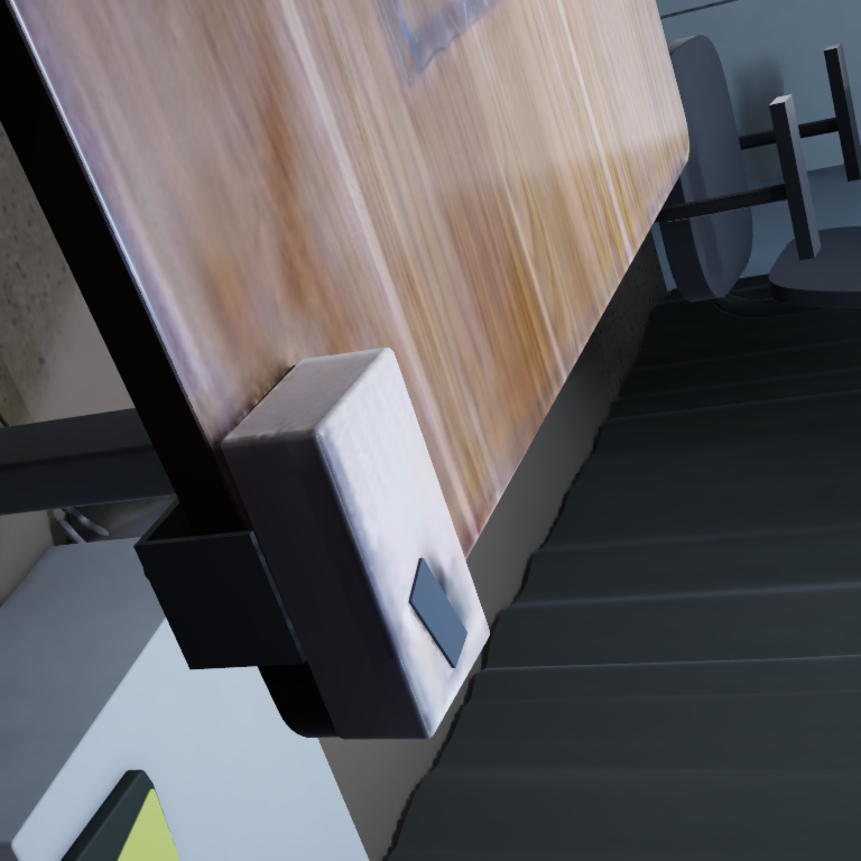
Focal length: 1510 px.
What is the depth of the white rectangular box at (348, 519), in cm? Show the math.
True span ≈ 15.4 cm
Edge pixels: (295, 365), (424, 738)
Span in the image = sqrt((424 - 295)^2 + (738 - 365)^2) = 395 px
Distance = focal length * true span / span in the image = 1510 * 15.4 / 395 = 58.9 cm
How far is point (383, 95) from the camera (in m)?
0.72
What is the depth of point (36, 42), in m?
0.49
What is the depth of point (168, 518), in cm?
60.4
